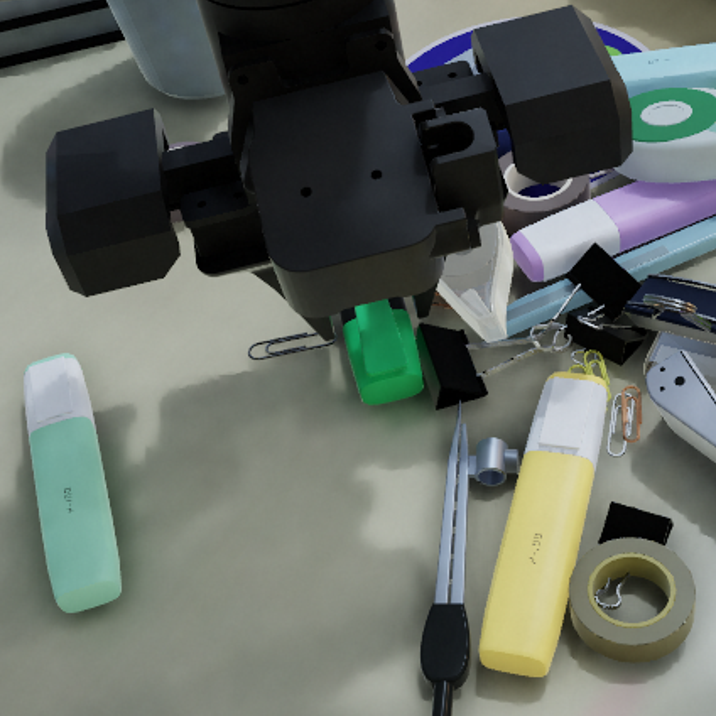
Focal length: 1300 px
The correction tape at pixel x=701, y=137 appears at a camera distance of 48.4 centimeters.
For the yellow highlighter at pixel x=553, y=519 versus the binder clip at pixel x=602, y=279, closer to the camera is the yellow highlighter.
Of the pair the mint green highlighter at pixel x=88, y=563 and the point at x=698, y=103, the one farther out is the point at x=698, y=103.
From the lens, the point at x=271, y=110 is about 36.9 centimeters away.
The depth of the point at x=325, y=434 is 46.8 centimeters.
